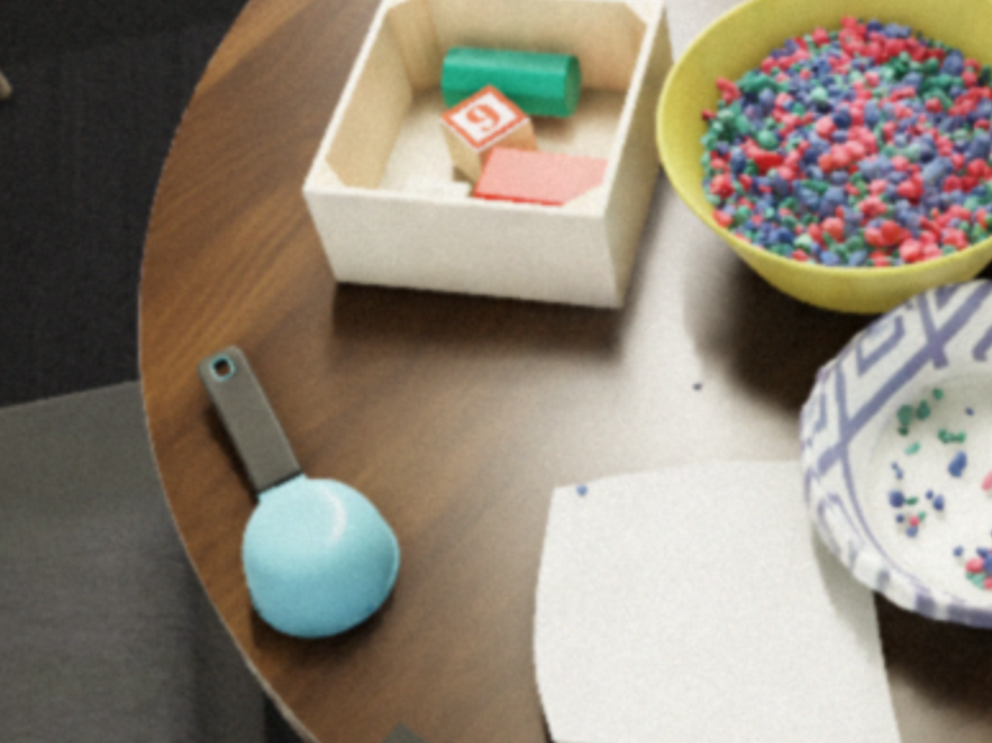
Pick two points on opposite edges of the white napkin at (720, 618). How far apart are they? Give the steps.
Real size ~ 12.8 cm
Edge pixels: (536, 618), (876, 618)
Size in pixels = 876 - 536 = 340 px
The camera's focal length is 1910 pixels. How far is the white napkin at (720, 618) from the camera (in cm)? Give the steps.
Depth = focal length * real size / size in pixels = 1910 * 12.8 / 340 = 71.9 cm
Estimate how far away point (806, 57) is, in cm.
85.5
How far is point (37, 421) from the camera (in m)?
1.657
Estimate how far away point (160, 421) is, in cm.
81.7
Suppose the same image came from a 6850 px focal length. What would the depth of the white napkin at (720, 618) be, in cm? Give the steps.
Depth = focal length * real size / size in pixels = 6850 * 12.8 / 340 = 257.9 cm
